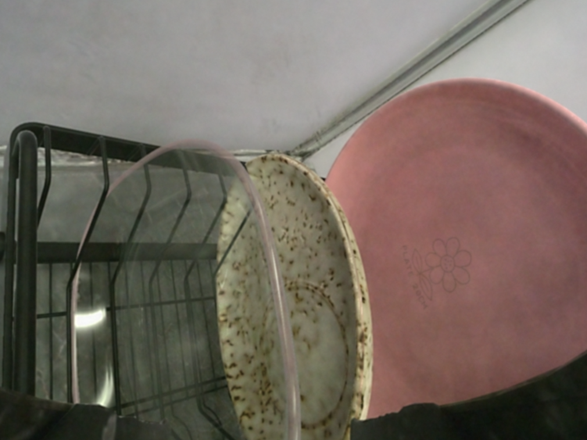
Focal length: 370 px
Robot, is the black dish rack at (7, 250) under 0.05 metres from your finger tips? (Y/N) N
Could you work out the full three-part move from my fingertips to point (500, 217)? Head 0.114 metres to the right, 0.026 metres up and 0.099 metres forward.
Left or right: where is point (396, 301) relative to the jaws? Right, no doubt.
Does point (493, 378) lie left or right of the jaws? Right!
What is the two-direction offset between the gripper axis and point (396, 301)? The in-plane displacement from the gripper axis to point (396, 301) amounts to 0.084 metres to the right and 0.037 metres down.
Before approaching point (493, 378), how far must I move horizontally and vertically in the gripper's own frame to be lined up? To line the gripper up with point (493, 378) in its own frame, it should move 0.108 metres to the right and 0.048 metres down.
